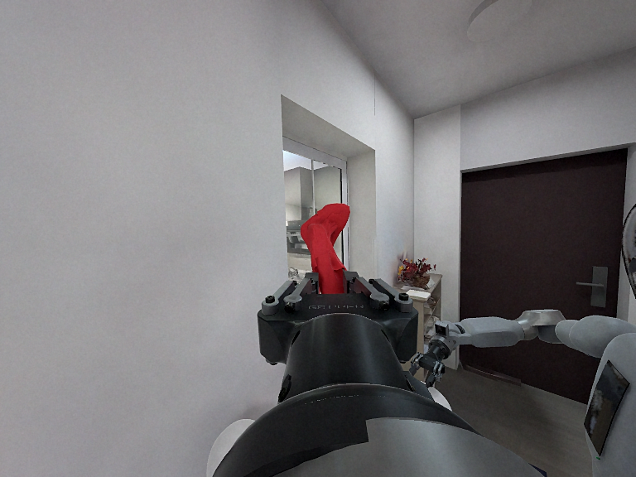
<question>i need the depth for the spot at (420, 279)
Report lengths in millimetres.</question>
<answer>I'd estimate 1740mm.</answer>
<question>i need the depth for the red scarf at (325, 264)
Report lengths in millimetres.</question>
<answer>I'd estimate 198mm.</answer>
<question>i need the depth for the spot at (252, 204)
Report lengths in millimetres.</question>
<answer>I'd estimate 765mm.</answer>
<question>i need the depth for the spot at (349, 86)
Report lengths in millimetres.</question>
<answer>I'd estimate 1259mm.</answer>
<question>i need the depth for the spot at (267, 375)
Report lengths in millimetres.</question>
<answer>I'd estimate 828mm.</answer>
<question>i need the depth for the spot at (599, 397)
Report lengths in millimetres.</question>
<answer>I'd estimate 372mm.</answer>
